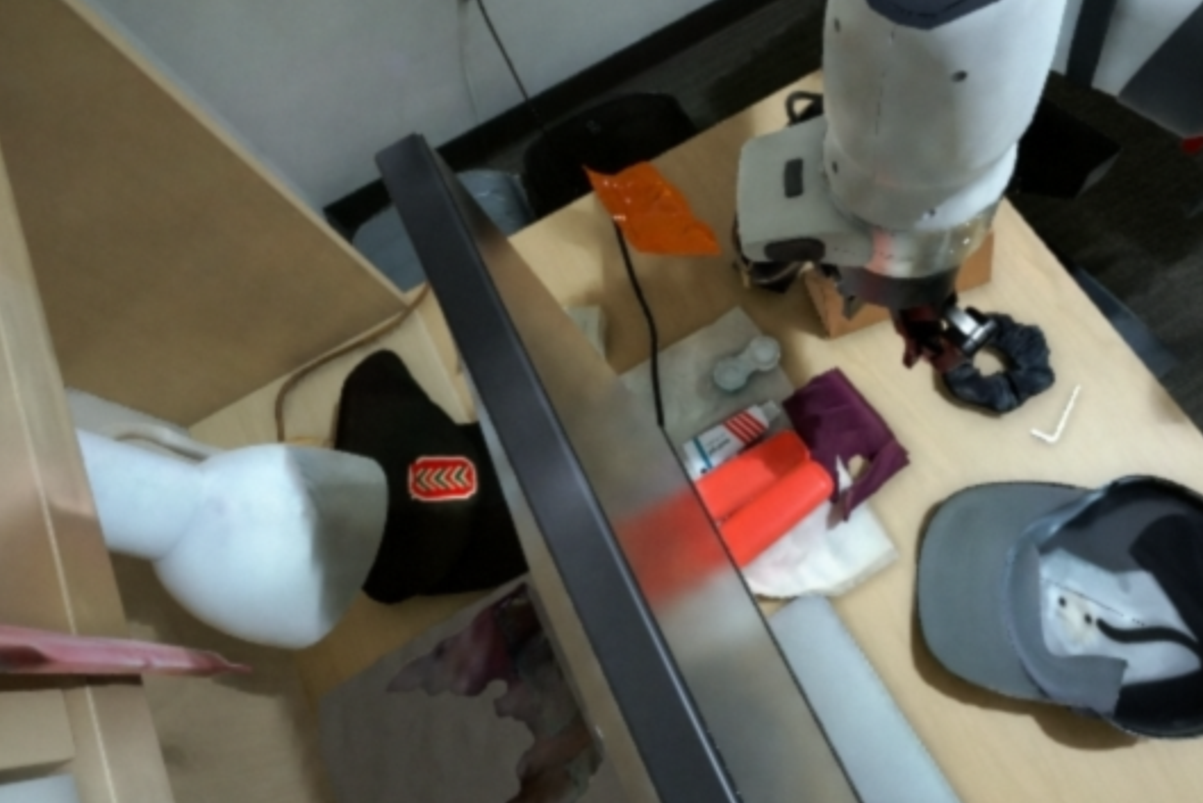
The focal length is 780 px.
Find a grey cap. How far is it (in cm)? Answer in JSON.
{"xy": [1135, 578], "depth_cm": 63.7}
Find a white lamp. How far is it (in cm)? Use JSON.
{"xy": [301, 531], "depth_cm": 40.5}
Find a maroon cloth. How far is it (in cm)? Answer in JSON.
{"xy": [826, 428], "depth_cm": 70.0}
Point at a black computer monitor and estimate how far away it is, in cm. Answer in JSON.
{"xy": [692, 690], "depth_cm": 16.8}
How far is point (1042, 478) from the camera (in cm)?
67.2
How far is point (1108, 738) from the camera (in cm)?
60.5
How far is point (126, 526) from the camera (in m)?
0.37
